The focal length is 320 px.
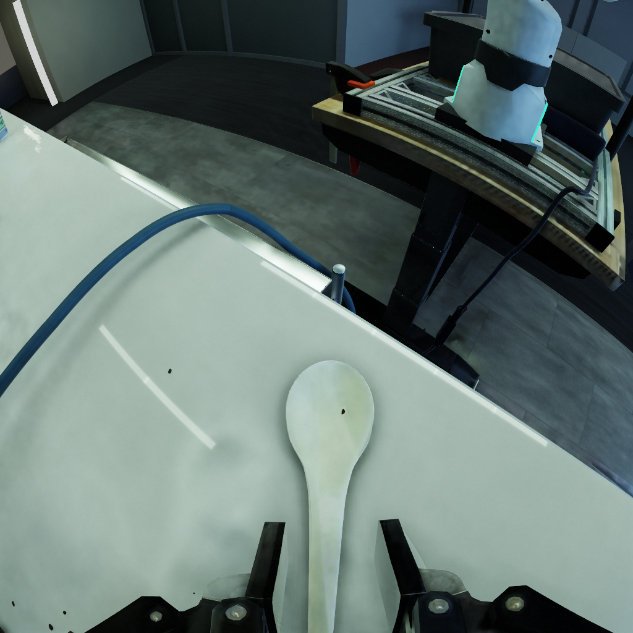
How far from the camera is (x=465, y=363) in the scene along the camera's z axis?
35.59 inches

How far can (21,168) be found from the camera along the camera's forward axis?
0.935 feet

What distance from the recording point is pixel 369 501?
0.404ft

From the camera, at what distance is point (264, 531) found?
8.7 cm

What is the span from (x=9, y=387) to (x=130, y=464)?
117 mm

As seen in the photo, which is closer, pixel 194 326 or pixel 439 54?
pixel 194 326

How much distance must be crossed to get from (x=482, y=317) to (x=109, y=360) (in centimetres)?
126.8

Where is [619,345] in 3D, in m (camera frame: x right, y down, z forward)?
(1.490, 0.141, 1.084)

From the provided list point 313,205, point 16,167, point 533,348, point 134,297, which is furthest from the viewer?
point 313,205

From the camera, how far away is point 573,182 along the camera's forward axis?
37.7 centimetres

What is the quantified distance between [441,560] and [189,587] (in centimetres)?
11.3

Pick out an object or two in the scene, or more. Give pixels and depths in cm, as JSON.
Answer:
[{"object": "beige spoon", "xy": [326, 418], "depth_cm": 14.0}, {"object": "blue cable", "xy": [238, 214], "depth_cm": 21.4}]

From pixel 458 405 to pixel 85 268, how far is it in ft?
0.821

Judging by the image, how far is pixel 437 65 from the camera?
20.95 inches

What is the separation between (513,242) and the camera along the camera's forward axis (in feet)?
1.533

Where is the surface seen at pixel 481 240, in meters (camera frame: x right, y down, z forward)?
(0.780, -0.362, 1.363)

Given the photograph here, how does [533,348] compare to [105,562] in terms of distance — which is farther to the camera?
[533,348]

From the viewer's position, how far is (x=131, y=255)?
0.191 m
